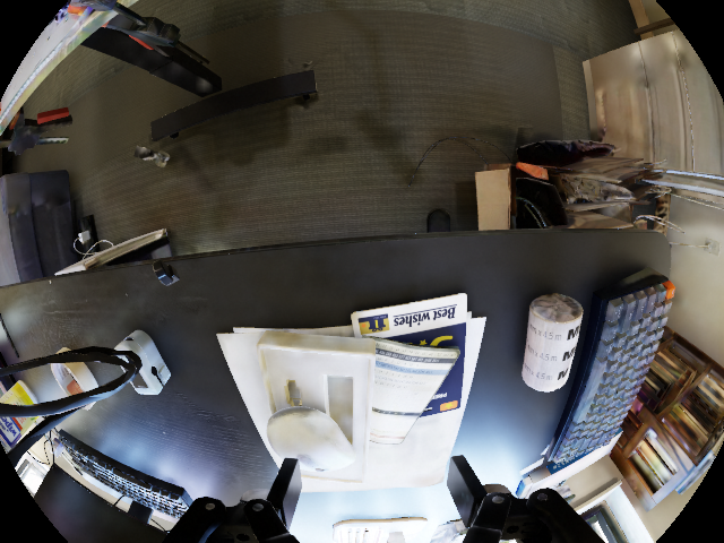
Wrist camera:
Query: What's the distance from my viewpoint to the bandage roll at <558, 338>? (Unit: centimetres) Just the number.
Result: 17.5
Query: Which is the more faraway one, the spot at pixel <135, 138> or the leaflet at <419, 319>?
Result: spot at pixel <135, 138>
Query: Is the spot at pixel <335, 316> farther from the camera than the black keyboard at <175, 498>? Reply YES or NO.
Result: NO
Query: Checking: how far is the spot at pixel <543, 324> from my camera right now? (Unit: centimetres) Just the number.
Result: 18.2
Query: How distant is the bandage roll at <558, 338> from the spot at pixel <524, 483>? (Unit: centimetres) Just the number.
Result: 38.2
Query: From the camera, how far is the spot at pixel <327, 542>? (Unit: centimetres) Just the number.
Result: 41.4
